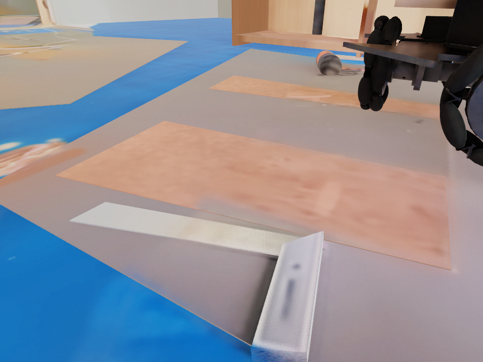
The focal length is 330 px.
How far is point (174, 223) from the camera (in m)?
0.348
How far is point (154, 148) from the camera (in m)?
0.520
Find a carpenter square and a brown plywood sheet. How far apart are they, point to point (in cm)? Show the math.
Carpenter square: at (289, 293), depth: about 24.8 cm
Brown plywood sheet: at (397, 215), depth: about 37.6 cm
Offset across the image: about 14.3 cm
Depth offset = 37.6 - 24.8 = 12.8 cm
Straight-line distance = sqrt(offset across the image^2 + depth offset^2) = sqrt(14.3^2 + 12.8^2) = 19.2 cm
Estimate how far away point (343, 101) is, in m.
0.807
